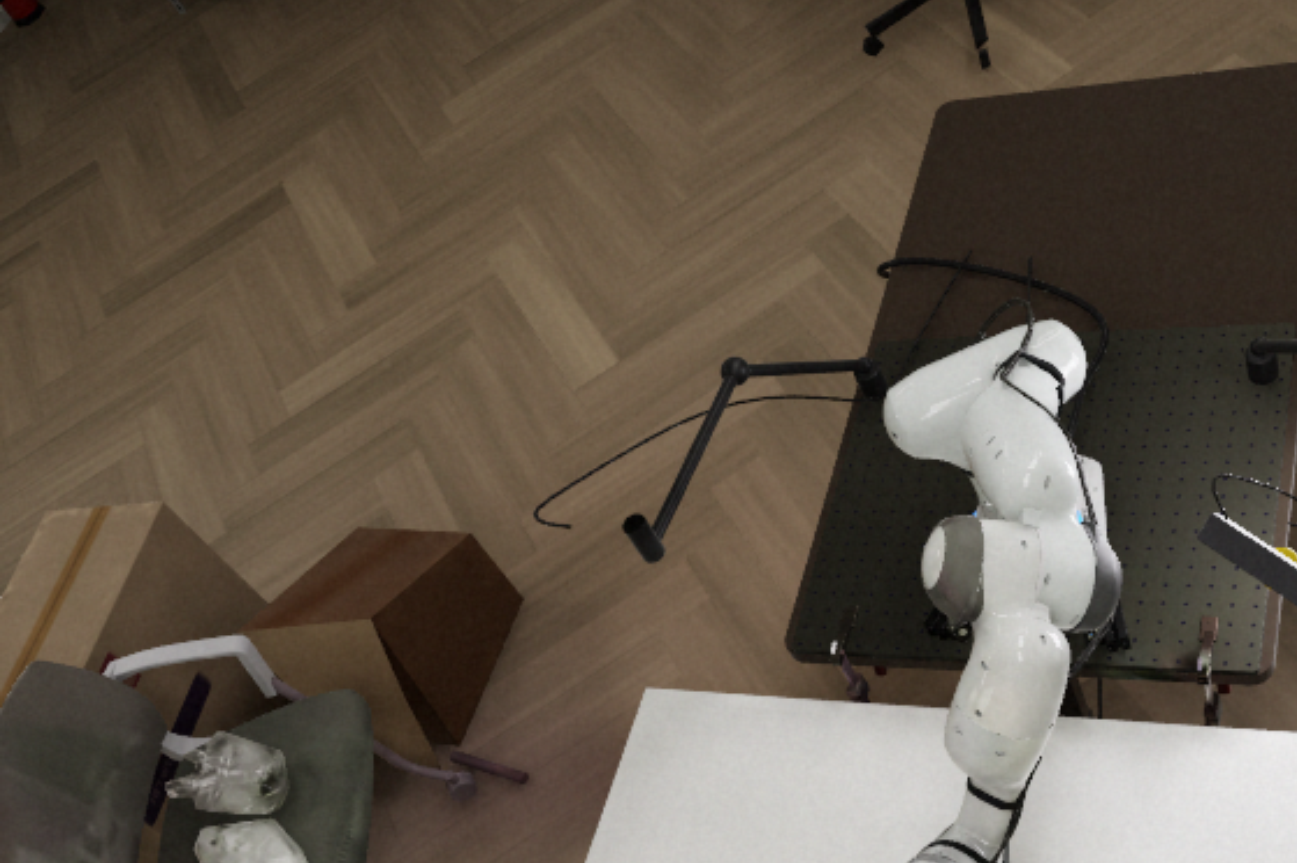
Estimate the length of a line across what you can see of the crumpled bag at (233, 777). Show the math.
Real size ≈ 17.1 cm
Edge pixels: (197, 765), (287, 795)
Apparent size = √((287 − 197)² + (795 − 765)²) = 95 px
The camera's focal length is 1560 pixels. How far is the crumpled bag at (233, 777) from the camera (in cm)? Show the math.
Depth = focal length × real size / apparent size = 1560 × 17.1 / 95 = 280.8 cm
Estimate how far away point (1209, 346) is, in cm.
232.4
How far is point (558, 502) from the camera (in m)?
3.80
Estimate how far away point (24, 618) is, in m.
3.22
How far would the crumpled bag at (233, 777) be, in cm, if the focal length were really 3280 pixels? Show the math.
Depth = focal length × real size / apparent size = 3280 × 17.1 / 95 = 590.4 cm
